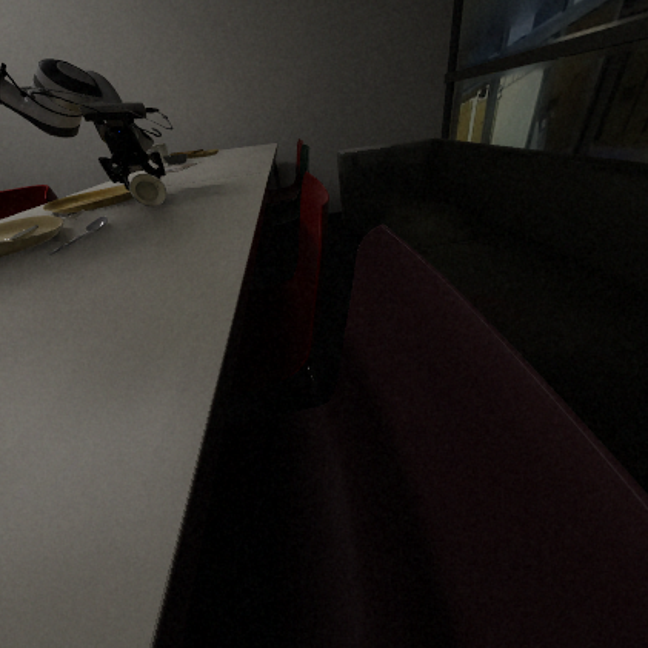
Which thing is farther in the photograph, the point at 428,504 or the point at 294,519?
the point at 294,519

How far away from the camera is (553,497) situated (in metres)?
0.118

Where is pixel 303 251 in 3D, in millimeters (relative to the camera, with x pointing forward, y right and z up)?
(816, -53, 222)

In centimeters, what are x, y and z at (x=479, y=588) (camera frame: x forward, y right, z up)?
(17.3, 9.5, -15.7)

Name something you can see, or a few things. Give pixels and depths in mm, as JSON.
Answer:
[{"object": "white cup", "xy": [143, 191], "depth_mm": 760}, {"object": "red chair", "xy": [282, 337], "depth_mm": 734}]

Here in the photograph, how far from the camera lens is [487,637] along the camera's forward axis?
6.50 inches

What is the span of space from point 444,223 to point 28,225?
5.113 ft

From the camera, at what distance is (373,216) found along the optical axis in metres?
1.657

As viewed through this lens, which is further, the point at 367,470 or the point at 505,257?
the point at 505,257

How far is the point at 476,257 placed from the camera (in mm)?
1089

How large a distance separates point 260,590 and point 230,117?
9.062 ft

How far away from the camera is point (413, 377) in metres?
0.261

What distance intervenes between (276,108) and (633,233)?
241.4cm

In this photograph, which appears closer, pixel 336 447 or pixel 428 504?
pixel 428 504

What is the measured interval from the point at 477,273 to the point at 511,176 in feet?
2.028

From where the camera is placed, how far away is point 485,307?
840 millimetres

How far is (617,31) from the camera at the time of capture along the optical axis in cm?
91.9

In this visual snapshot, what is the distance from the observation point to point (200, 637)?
13.65 inches
